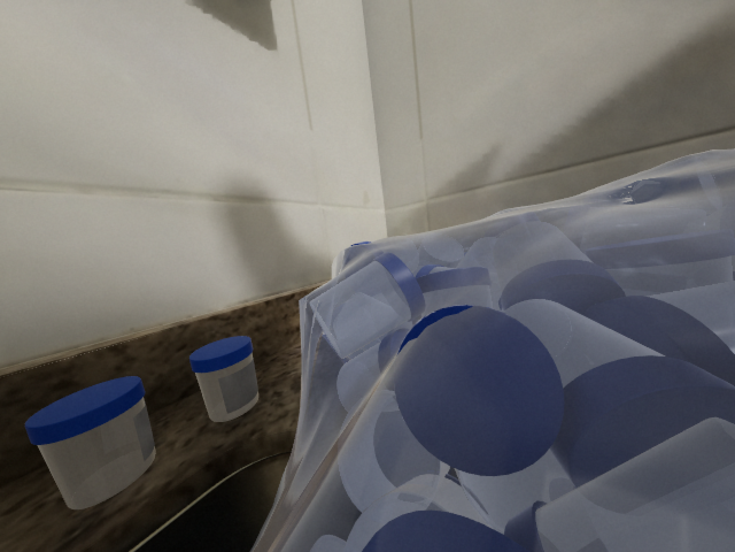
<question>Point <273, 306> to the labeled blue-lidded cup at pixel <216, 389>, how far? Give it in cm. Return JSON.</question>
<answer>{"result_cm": 12.8}</answer>
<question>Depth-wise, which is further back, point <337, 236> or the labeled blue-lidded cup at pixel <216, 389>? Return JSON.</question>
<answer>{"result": "point <337, 236>"}</answer>
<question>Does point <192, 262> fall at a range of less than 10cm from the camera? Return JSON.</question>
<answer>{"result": false}</answer>
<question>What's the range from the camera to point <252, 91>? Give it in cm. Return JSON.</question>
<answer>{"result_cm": 29.6}</answer>
